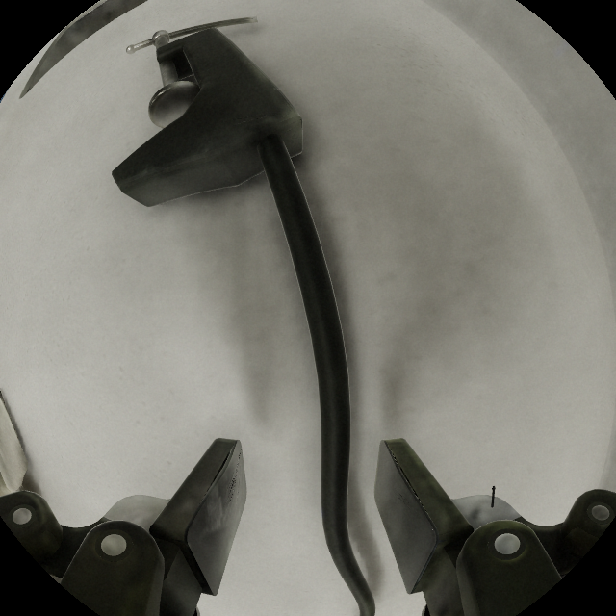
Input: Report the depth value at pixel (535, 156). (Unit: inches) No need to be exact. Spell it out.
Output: Three inches.
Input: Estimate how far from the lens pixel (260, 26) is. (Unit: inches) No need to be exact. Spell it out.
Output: Three inches.
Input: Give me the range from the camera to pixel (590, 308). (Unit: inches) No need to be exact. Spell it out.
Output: Three inches.
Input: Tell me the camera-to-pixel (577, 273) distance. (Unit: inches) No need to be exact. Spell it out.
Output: Three inches.
